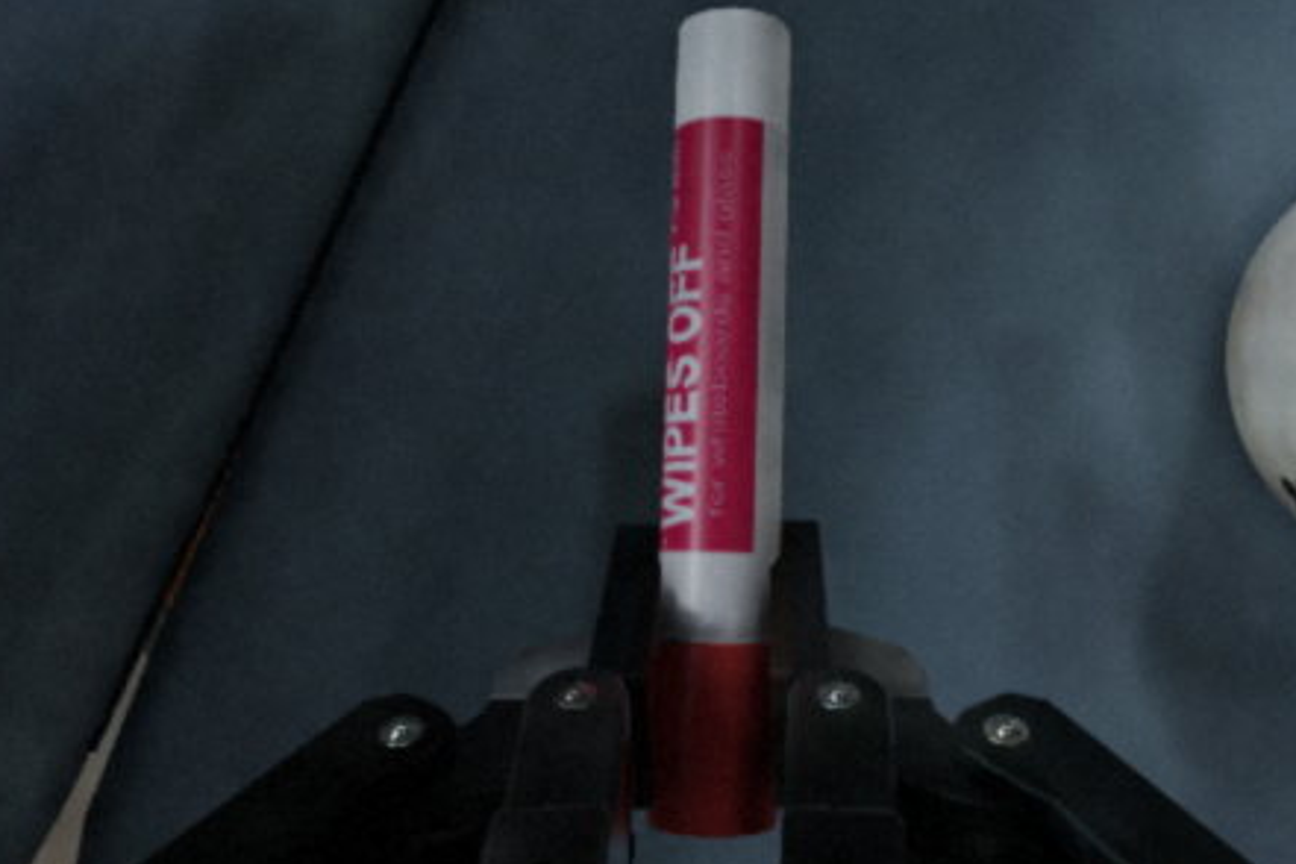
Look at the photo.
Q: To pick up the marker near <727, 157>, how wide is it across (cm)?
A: 1.7 centimeters
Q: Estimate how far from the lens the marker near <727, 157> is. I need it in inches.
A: 6.9 inches
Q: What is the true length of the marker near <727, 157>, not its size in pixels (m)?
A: 0.090 meters
